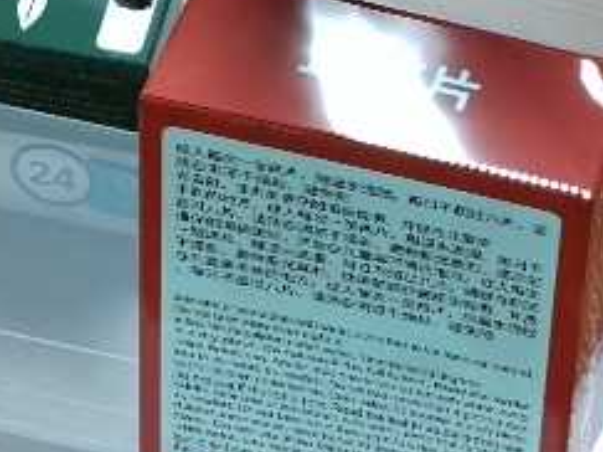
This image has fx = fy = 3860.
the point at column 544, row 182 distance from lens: 55.2 centimetres.
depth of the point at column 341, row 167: 56.0 centimetres.
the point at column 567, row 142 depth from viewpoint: 55.7 centimetres.
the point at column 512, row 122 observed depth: 56.0 centimetres.
